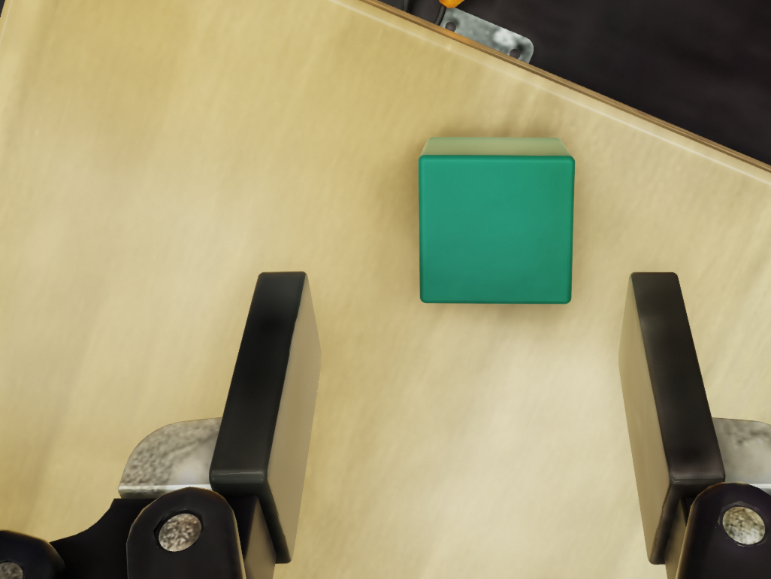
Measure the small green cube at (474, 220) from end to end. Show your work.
Real size: about 2.5 cm
Endpoints: (418, 220), (573, 221)
Size in pixels = sqrt((573 - 418)^2 + (221 - 220)^2) = 155 px
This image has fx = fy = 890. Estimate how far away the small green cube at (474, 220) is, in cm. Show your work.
Distance = focal length * real size / size in pixels = 890 * 2.5 / 155 = 14.4 cm
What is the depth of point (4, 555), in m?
0.097
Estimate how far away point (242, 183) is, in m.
0.172
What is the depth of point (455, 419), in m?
0.182
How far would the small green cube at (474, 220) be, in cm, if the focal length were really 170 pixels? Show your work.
Distance = focal length * real size / size in pixels = 170 * 2.5 / 155 = 2.7 cm
